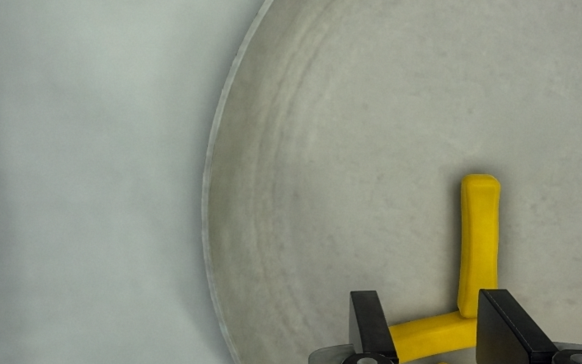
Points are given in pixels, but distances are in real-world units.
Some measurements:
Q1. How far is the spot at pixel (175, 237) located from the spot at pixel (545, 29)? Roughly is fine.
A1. Roughly 6 in.

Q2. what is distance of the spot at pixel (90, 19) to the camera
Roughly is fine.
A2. Roughly 9 in.

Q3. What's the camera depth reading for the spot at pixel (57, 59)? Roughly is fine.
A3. Roughly 9 in.

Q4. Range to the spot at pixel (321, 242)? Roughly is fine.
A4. Roughly 9 in.

